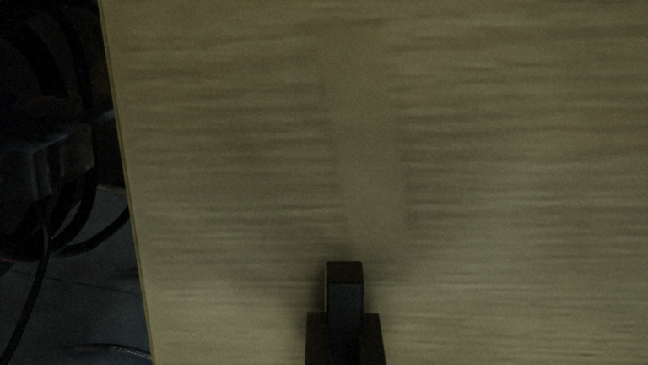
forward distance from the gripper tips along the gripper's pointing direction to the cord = 8 cm
